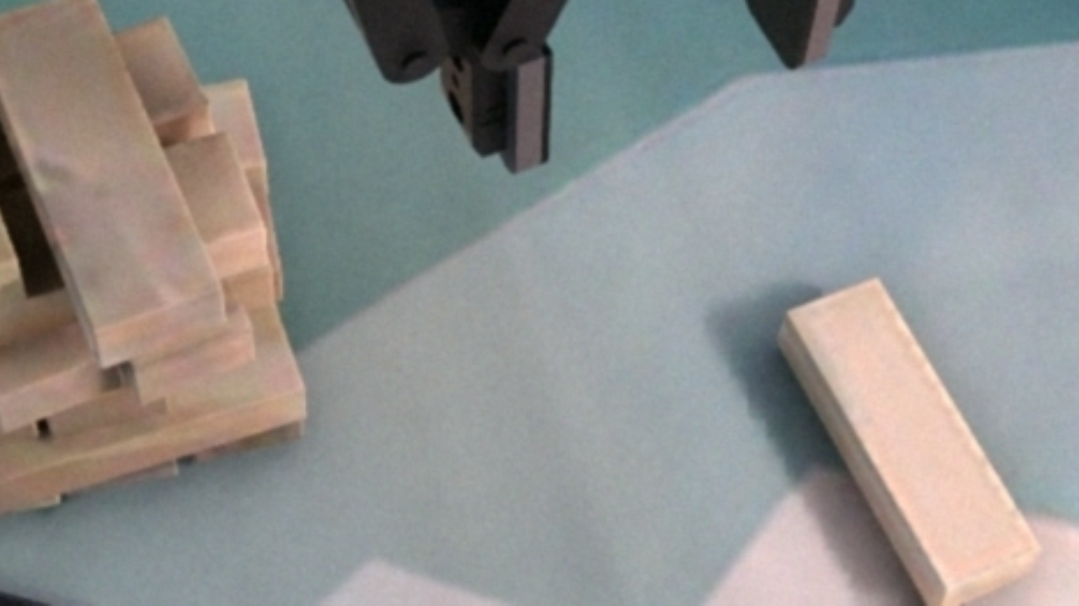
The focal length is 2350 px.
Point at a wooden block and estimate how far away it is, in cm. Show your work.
Location: (936, 528)
Edge pixels: (823, 296), (991, 589)
Span in the image = √((991 − 823)² + (589 − 296)²) = 338 px
Actual span ≈ 7.7 cm
Distance from the camera = focal length × actual span ÷ span in the image = 2350 × 7.7 ÷ 338 = 53.5 cm
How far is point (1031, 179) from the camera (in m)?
0.588
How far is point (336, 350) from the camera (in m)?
0.542
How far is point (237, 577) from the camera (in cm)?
50.9
